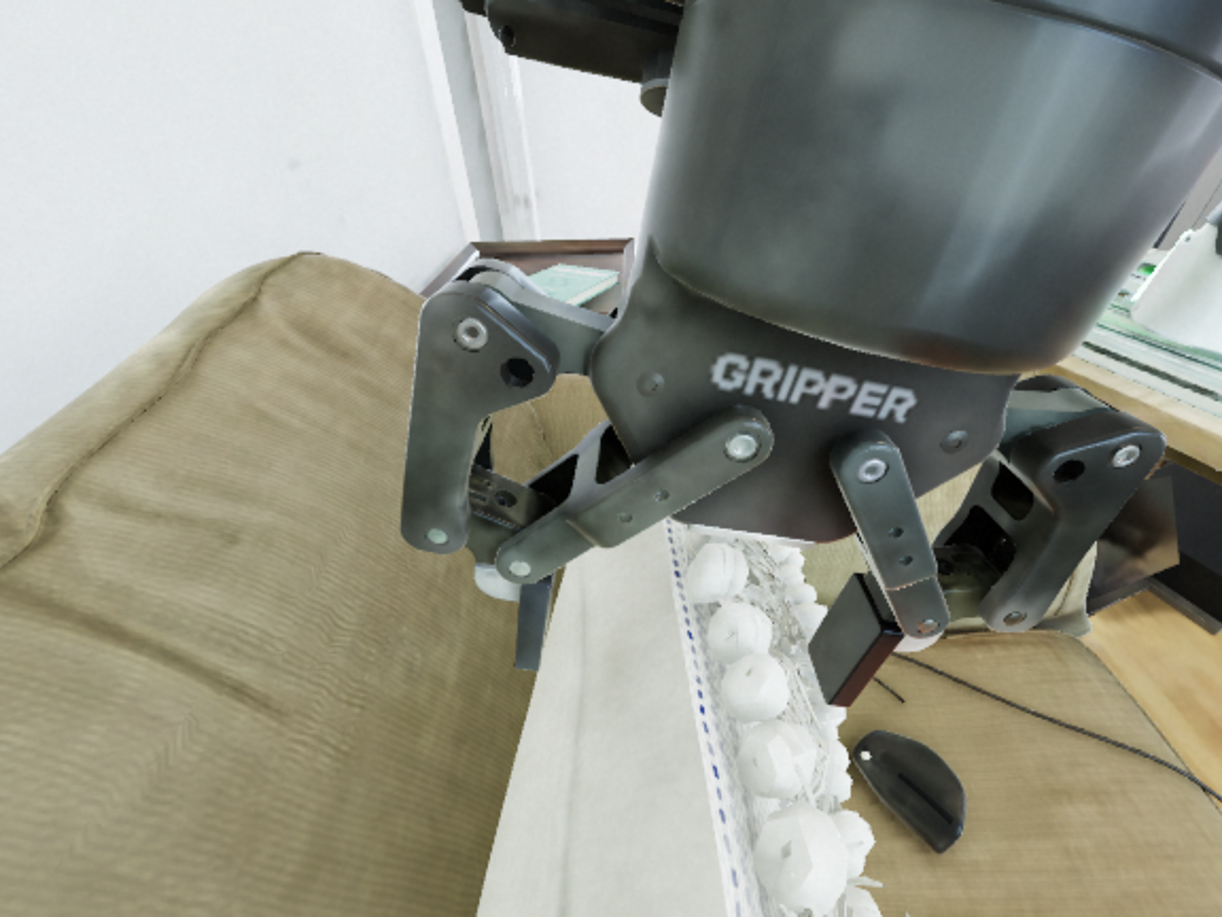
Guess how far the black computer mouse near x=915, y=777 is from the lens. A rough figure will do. Roughly 46 centimetres.
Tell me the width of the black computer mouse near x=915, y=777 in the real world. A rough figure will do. Somewhere near 7 centimetres.
